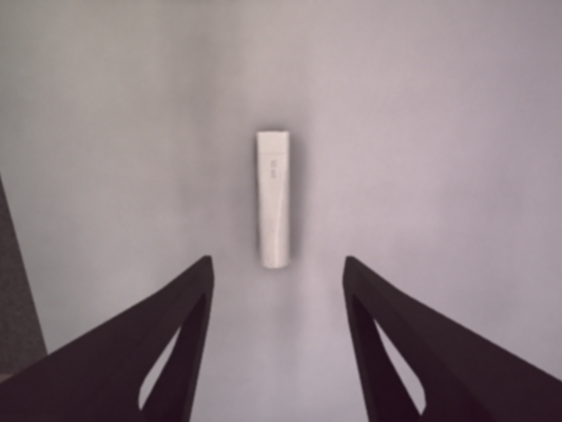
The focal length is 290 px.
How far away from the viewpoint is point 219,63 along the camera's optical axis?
17.4cm

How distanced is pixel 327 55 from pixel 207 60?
0.073 meters

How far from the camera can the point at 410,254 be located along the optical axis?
215mm

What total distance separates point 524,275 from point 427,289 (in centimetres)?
7.3

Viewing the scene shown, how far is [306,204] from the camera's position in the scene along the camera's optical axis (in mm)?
202

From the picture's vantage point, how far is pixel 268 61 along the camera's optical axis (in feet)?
0.573

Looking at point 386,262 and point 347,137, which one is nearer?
point 347,137

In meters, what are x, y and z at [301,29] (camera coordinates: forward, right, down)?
(0.170, 0.012, -0.107)

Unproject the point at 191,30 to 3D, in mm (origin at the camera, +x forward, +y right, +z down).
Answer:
(169, -53, -107)

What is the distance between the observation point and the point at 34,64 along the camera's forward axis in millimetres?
172

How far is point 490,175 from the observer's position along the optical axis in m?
0.199

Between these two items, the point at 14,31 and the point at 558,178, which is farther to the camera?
the point at 558,178

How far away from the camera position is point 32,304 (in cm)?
92.6

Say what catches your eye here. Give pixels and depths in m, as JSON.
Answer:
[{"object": "white tube", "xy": [274, 146], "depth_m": 0.170}]

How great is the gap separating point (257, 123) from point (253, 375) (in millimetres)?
206

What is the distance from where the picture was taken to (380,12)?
16.8 cm

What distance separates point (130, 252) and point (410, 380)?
25.5 cm
